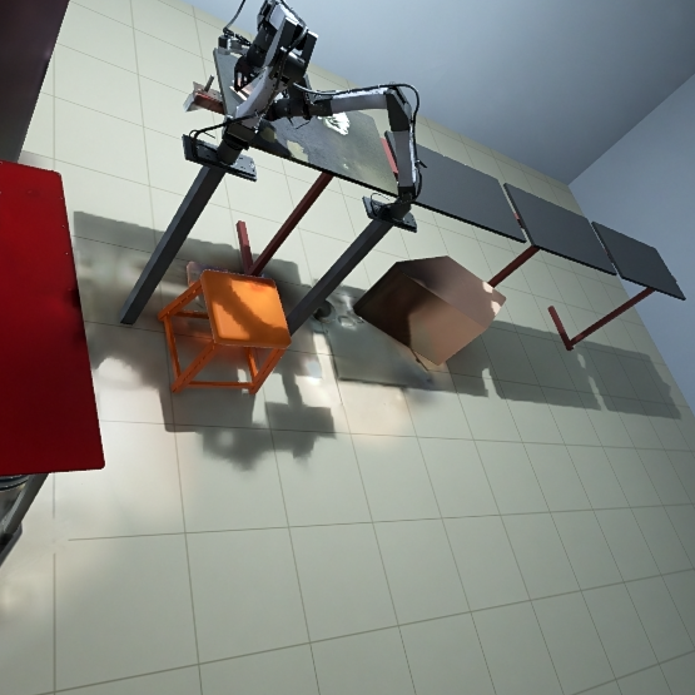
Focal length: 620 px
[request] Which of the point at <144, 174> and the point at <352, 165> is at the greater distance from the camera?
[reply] The point at <144, 174>
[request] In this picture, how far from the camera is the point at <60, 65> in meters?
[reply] 2.95 metres
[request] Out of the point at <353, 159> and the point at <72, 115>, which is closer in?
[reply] The point at <353, 159>
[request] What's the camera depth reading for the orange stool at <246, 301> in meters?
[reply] 2.27 metres
